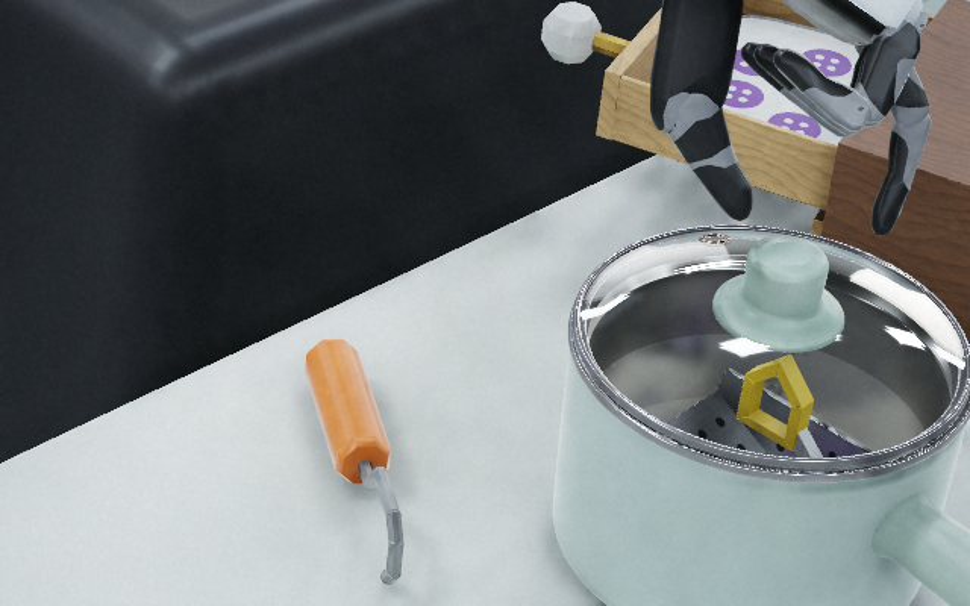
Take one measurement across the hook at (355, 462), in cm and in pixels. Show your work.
Physical size ~ 2.3 cm
Endpoints: (335, 469), (390, 450)
Apparent size = sqrt((390 - 335)**2 + (469 - 450)**2) = 58 px
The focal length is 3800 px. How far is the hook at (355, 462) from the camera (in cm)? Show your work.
Distance = focal length * physical size / apparent size = 3800 * 2.3 / 58 = 150.7 cm
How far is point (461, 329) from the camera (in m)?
1.618
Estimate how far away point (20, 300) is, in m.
1.918
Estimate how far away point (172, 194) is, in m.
1.805
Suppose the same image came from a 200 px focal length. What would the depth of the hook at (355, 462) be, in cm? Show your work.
Distance = focal length * physical size / apparent size = 200 * 2.3 / 58 = 7.9 cm
